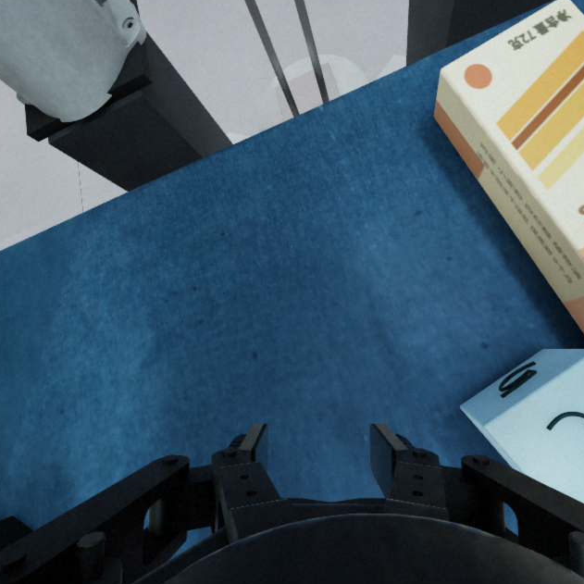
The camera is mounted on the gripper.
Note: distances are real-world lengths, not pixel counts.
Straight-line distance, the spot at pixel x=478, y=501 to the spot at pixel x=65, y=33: 490 millimetres.
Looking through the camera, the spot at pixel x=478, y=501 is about 97 millimetres away.
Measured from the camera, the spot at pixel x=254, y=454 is 119 millimetres away.
